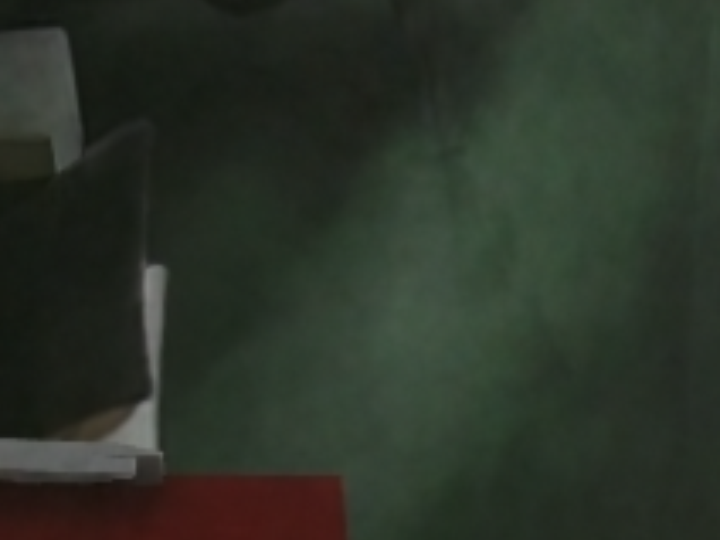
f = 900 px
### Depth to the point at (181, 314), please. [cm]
69.4 cm

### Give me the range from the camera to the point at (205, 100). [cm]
74.6 cm

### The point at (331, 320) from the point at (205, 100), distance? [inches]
8.5 in

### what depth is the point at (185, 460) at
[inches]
26.5 in

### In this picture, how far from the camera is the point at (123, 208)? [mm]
707 mm

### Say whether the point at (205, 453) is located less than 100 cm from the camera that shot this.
yes

